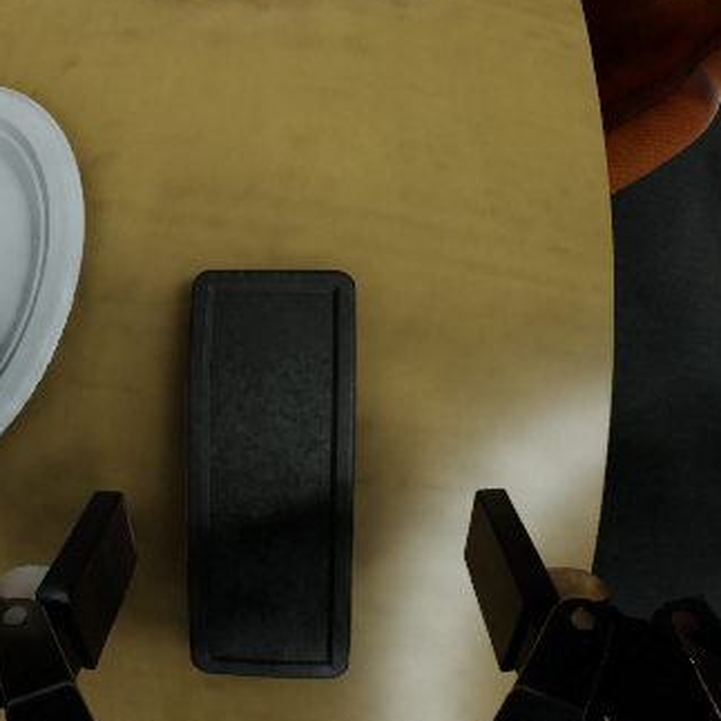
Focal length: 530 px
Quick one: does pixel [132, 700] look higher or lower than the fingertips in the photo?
Lower.

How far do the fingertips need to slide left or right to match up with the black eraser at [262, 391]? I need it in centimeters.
1.2 cm left.

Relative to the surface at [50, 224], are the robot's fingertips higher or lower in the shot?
Lower.

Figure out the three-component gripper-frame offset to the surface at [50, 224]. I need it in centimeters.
9.3 cm left / 6.5 cm up / 7.0 cm forward.

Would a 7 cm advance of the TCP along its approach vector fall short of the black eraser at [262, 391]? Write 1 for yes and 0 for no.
0

